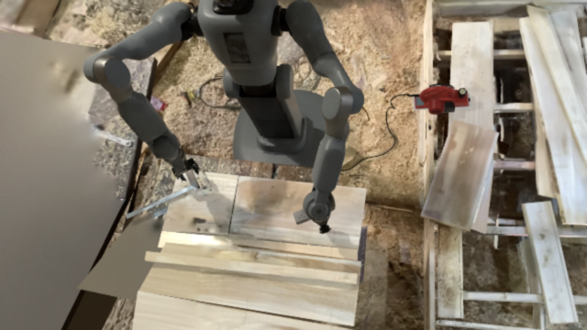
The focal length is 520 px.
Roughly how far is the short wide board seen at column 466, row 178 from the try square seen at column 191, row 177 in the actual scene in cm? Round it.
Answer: 126
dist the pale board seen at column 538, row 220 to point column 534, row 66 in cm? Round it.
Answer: 78
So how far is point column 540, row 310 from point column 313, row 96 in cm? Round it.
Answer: 150
